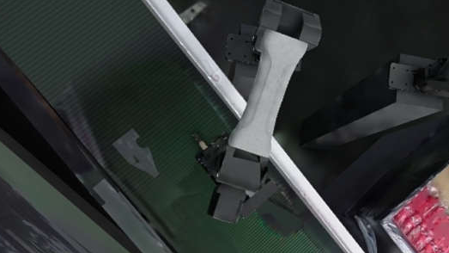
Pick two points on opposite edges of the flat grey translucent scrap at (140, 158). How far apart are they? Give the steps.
Actual size ≈ 11.7 cm
Edge pixels: (122, 136), (156, 176)
Size in the image = √((156 − 122)² + (176 − 136)²) = 52 px
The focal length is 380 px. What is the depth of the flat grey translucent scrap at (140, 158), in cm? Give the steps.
Depth = focal length × actual size ÷ size in the image = 380 × 11.7 ÷ 52 = 85.5 cm
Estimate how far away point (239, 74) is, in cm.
99.6
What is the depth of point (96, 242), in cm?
99.6
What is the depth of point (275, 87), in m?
0.566
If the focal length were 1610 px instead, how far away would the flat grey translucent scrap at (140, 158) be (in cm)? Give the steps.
Depth = focal length × actual size ÷ size in the image = 1610 × 11.7 ÷ 52 = 362.2 cm
